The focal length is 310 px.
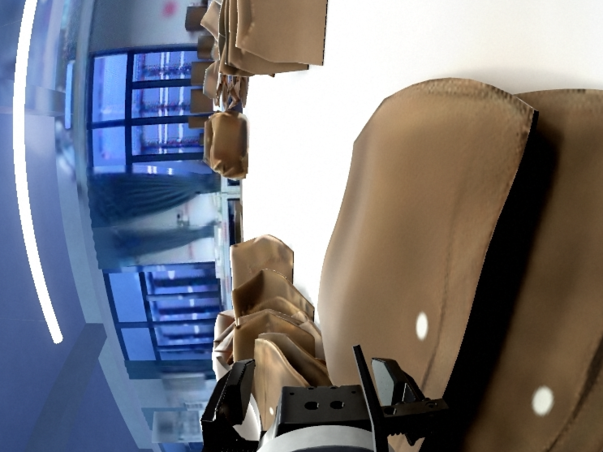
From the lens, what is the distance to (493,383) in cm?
18.7

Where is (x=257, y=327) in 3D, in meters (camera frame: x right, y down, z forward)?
(-0.111, 0.258, 0.766)

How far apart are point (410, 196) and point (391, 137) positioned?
0.08 metres

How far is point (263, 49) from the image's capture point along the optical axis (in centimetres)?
68.6

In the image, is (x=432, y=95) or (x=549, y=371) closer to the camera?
(x=549, y=371)

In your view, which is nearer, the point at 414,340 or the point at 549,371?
the point at 549,371

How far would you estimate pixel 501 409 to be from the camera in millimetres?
175

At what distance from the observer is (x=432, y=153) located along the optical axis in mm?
250

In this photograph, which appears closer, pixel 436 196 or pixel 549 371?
pixel 549 371

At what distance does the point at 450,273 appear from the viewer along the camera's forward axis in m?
0.21

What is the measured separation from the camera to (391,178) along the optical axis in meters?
0.31

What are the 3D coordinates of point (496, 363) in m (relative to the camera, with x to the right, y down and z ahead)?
(0.146, 0.102, 0.188)

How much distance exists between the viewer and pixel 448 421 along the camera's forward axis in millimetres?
222

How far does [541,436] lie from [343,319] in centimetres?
27.0

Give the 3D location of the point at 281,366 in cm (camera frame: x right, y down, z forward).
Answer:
(-4.1, 28.7, 59.8)

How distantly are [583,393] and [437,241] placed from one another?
158 millimetres

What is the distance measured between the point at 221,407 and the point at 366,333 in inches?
9.09

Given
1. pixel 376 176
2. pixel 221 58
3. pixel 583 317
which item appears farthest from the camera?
pixel 221 58

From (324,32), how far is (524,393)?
62.1cm

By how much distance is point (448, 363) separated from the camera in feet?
0.64

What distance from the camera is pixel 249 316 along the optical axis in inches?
32.75

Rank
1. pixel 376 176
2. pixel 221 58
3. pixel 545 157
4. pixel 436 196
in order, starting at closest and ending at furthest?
1. pixel 545 157
2. pixel 436 196
3. pixel 376 176
4. pixel 221 58

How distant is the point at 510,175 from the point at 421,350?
16.3 cm
